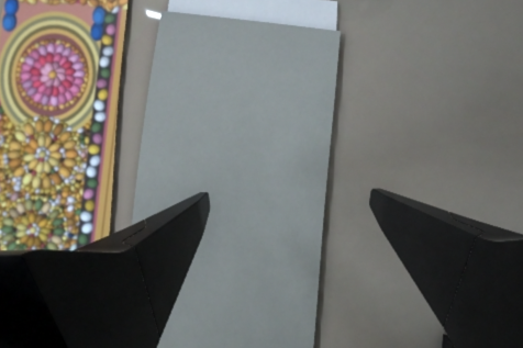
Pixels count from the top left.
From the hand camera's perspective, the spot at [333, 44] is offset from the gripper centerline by 89 mm up.
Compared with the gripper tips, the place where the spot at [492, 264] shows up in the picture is lower.
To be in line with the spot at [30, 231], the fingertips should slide 187 mm left.
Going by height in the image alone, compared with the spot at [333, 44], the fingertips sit lower.
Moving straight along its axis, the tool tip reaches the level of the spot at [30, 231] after 34 mm.
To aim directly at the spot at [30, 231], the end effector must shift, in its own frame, down.
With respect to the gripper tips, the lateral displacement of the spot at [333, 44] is 38 mm right.
